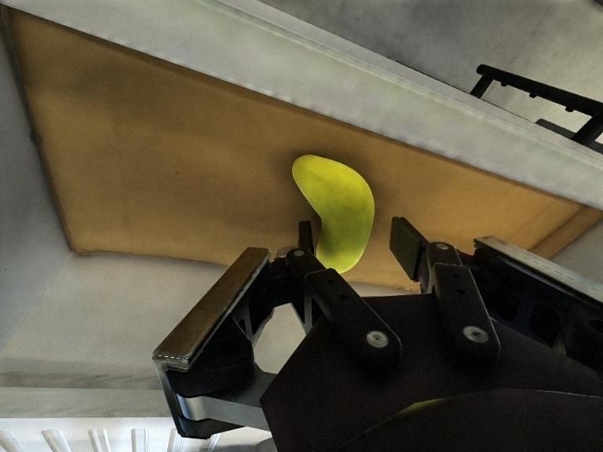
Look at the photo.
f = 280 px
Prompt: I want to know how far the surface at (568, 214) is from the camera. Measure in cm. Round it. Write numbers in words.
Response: Nineteen centimetres

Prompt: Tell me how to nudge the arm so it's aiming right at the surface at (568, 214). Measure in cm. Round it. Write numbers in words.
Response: Right: fifteen centimetres, up: zero centimetres

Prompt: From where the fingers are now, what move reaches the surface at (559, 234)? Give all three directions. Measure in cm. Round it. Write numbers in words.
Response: Right: sixteen centimetres, down: one centimetre, forward: two centimetres

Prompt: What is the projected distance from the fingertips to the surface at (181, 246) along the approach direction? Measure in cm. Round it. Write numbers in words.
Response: Two centimetres

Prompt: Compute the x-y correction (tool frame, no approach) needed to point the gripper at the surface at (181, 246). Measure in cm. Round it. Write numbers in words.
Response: Left: eleven centimetres, down: two centimetres

